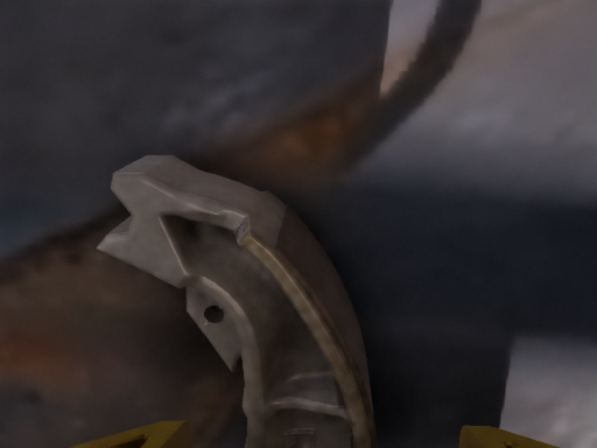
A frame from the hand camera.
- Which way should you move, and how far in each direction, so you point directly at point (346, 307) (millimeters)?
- 5 millimetres to the right and 25 millimetres up
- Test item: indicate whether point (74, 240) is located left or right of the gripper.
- left
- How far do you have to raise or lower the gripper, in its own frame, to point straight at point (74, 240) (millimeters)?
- 35 millimetres up
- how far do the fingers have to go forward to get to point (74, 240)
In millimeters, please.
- 20 millimetres
